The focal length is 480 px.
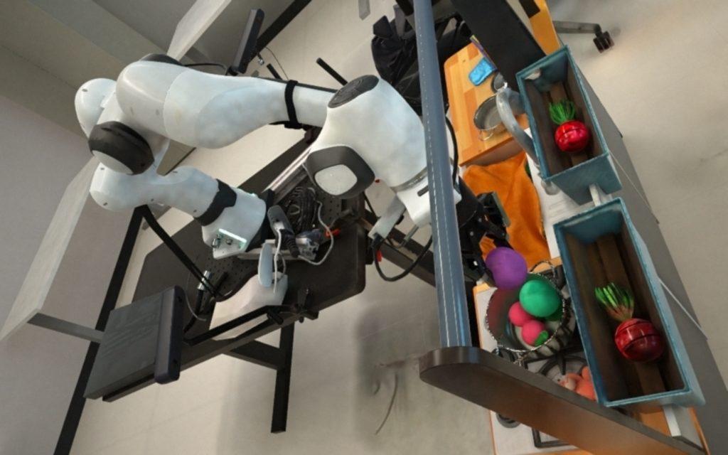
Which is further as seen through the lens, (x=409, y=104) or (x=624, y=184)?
(x=409, y=104)

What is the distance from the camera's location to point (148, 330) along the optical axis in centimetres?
153.4

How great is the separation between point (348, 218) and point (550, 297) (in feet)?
1.56

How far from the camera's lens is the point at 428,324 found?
1.74 metres

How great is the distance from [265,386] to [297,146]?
127.5 centimetres

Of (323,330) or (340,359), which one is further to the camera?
(323,330)

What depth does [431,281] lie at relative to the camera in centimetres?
149.4

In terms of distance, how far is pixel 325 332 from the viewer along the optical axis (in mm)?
2108

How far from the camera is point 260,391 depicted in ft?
7.37

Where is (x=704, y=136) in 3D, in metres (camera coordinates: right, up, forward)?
(0.960, 0.258, 1.353)

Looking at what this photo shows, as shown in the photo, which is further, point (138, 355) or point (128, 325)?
point (128, 325)

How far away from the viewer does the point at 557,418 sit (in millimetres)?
416

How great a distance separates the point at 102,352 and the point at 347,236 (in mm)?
1197

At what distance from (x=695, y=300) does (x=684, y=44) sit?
851 millimetres

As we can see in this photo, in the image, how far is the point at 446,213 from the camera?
38.4 centimetres

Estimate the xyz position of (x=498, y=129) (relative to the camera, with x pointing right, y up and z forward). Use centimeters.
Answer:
(30.3, 22.1, 108.3)

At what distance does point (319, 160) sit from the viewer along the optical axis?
63.2 centimetres
